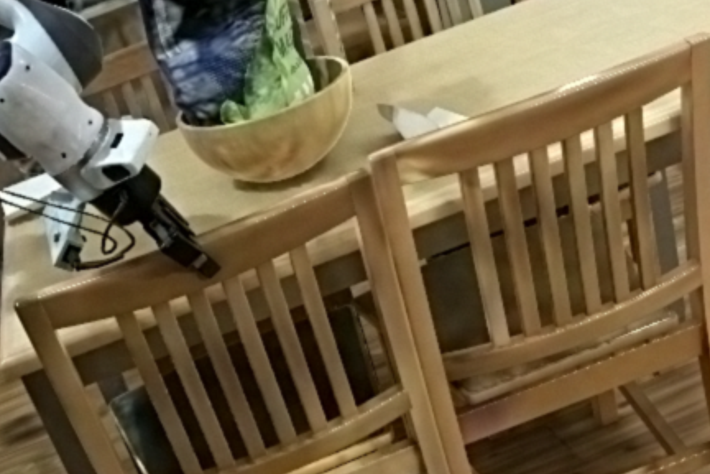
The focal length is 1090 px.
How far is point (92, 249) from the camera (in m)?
1.685
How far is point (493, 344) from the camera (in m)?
1.546
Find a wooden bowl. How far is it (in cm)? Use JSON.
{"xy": [296, 127], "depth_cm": 157.6}
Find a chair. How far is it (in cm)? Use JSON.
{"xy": [204, 458], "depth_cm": 168.3}
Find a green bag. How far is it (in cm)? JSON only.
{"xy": [275, 76], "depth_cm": 164.2}
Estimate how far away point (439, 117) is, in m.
1.700
